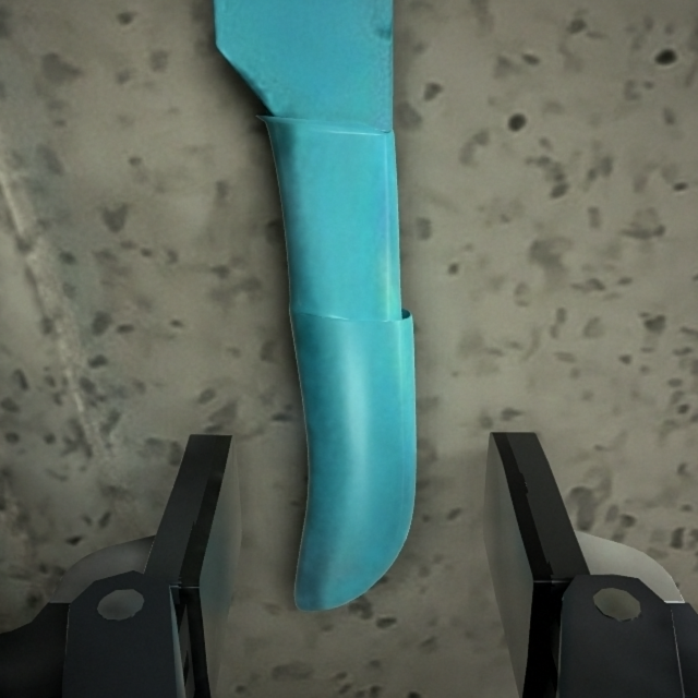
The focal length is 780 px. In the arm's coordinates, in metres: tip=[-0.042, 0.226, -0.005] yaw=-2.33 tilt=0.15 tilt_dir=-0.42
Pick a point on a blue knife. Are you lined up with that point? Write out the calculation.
Blue knife: at (348, 277)
Spot straight below the gripper: (364, 462)
Offset right in the picture ≈ -0.003 m
Offset up in the picture ≈ 0.033 m
Picture right, in the arm's axes = (cos(yaw), sin(yaw)) = (cos(-2.33), sin(-2.33)) = (-0.688, -0.725)
Picture up, in the arm's axes = (-sin(yaw), cos(yaw)) = (0.725, -0.688)
Move = offset right · picture right + offset up · picture up = -0.003 · (-0.688, -0.725) + 0.033 · (0.725, -0.688) = (0.026, -0.021) m
Goal = tip + move = (-0.042, 0.226) + (0.026, -0.021) = (-0.016, 0.205) m
Distance to move = √(0.026² + (-0.021)²) = 0.033 m
Lined up (within 0.02 m)? 0.033 ≥ 0.02, so no
